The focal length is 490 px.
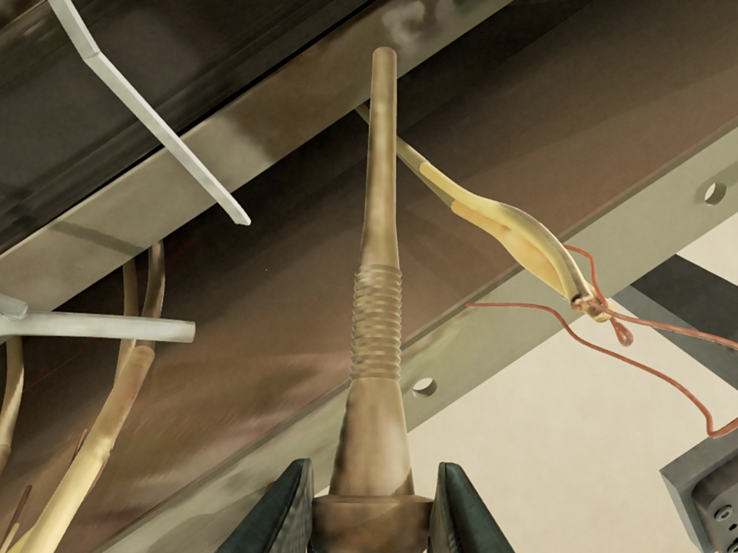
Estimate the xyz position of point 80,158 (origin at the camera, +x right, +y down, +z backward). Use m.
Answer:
(-0.150, -0.062, -0.271)

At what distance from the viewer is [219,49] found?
26.0 cm

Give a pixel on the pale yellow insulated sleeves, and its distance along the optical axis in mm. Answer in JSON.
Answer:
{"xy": [530, 236], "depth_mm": 164}

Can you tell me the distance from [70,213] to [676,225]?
313 millimetres

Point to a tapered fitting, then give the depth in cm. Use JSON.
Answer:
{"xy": [371, 514], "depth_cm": 8.0}

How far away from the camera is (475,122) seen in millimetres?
341

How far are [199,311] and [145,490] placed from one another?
0.149m

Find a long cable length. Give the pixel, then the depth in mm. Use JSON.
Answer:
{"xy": [114, 324], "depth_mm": 236}

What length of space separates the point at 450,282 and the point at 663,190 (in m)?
0.096

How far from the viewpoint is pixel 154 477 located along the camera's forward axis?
0.230m

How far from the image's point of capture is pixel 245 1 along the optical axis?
9.96 inches

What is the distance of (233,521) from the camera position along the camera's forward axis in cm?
22.5

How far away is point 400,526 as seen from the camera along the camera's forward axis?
81mm

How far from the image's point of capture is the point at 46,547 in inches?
7.16

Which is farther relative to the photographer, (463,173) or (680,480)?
(463,173)

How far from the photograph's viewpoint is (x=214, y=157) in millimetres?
290

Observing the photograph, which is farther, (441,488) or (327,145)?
(327,145)

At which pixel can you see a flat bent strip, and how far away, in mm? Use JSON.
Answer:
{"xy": [175, 145], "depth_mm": 238}

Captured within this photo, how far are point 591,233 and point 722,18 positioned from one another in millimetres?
175

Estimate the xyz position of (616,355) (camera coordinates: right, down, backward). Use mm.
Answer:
(72, 23, -137)
